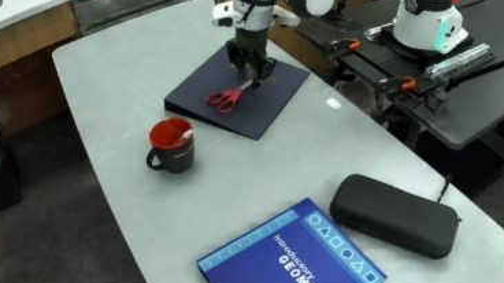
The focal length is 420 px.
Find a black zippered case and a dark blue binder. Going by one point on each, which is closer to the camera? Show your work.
Black zippered case: pixel (388, 207), depth ≈ 72.3 cm
Dark blue binder: pixel (260, 114), depth ≈ 96.8 cm
Compare the depths: 72.3 < 96.8
Closer to the camera: black zippered case
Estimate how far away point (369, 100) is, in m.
2.25
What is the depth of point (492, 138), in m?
1.91
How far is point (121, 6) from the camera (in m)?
1.42
